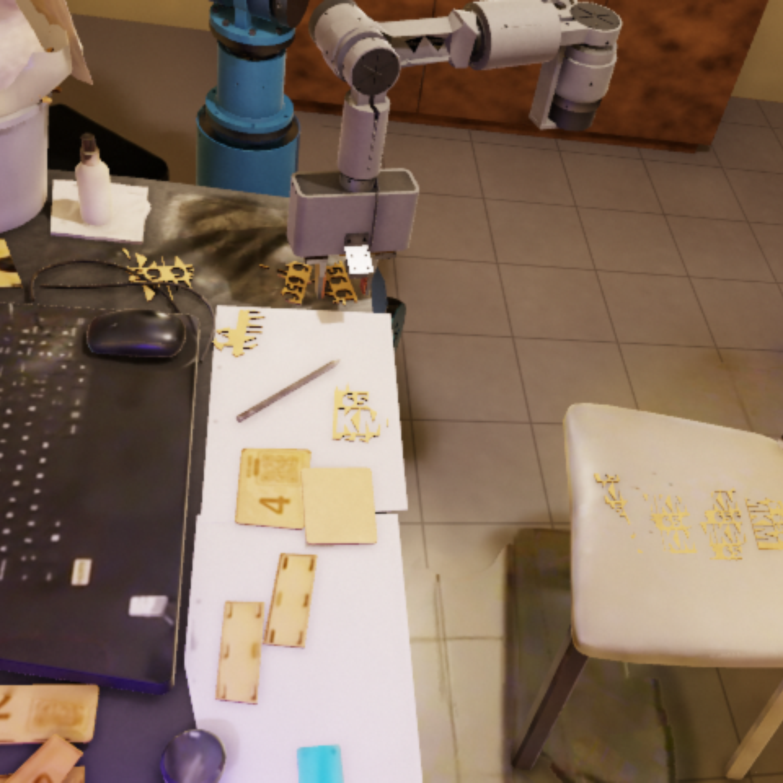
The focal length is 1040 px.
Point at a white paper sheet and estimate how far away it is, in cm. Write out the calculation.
Position in the image: (359, 697)
Edge pixels: (186, 650), (409, 648)
Apparent size = √((409 − 186)² + (650 − 648)²) = 223 px
Actual size ≈ 19.5 cm
Distance from the camera = focal length × actual size / apparent size = 1040 × 19.5 / 223 = 90.9 cm
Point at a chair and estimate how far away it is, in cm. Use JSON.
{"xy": [752, 620], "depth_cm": 145.0}
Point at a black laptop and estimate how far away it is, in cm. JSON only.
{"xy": [53, 439], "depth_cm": 100.4}
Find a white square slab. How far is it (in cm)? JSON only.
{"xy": [64, 212], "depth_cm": 124.9}
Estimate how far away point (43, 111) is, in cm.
115.8
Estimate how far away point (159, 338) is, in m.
1.085
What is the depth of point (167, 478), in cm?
100.3
